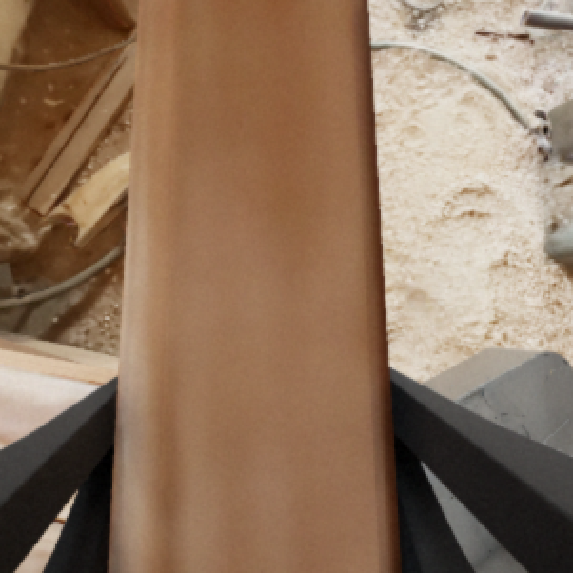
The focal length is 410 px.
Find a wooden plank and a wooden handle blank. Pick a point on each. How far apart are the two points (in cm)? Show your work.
Wooden plank: at (103, 103), depth ≈ 117.6 cm
Wooden handle blank: at (227, 440), depth ≈ 7.0 cm
Offset across the image ≈ 59.8 cm
Depth offset = 117.6 - 7.0 = 110.6 cm
Total distance = √(offset across the image² + depth offset²) = √(59.8² + 110.6²) = 125.7 cm
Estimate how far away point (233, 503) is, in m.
0.068
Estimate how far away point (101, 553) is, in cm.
7.5
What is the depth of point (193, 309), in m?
0.073
